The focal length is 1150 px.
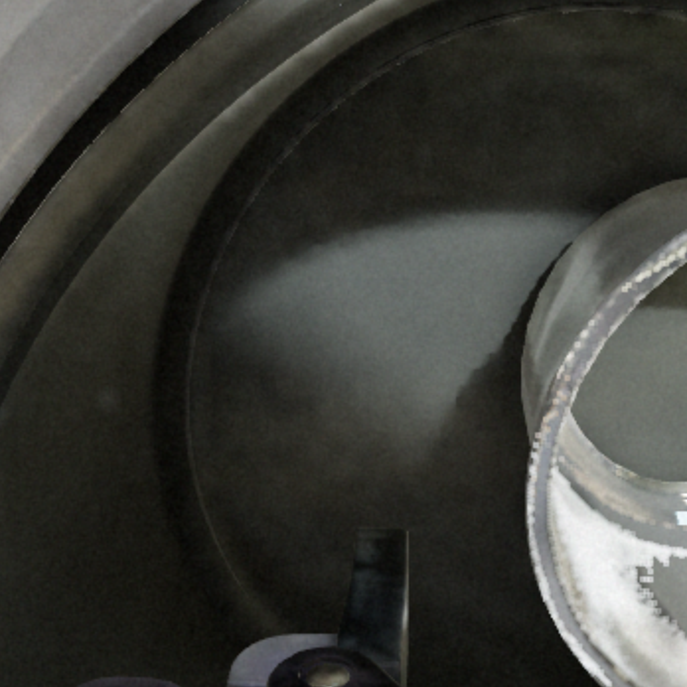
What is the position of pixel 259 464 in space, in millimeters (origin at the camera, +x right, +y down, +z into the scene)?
(-20, 29, 274)

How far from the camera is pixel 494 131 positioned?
9.92 inches

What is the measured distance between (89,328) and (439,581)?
14.1cm

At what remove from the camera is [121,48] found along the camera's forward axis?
0.12 meters

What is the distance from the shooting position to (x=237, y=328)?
0.866 ft

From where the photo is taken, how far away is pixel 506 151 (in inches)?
9.97

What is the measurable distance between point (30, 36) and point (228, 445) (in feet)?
0.53

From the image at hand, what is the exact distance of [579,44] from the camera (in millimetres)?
247

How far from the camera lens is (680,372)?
10.57 inches

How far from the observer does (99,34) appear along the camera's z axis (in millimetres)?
118

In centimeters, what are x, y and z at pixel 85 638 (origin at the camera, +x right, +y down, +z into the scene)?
(-4.5, 5.2, 20.6)

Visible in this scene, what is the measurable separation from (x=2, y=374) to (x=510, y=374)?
15.9 centimetres

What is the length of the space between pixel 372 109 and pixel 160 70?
13.2cm

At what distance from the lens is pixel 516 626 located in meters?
0.29

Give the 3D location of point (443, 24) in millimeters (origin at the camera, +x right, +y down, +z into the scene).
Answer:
(21, -68, 245)

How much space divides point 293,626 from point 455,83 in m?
0.14

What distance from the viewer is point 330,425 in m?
0.27
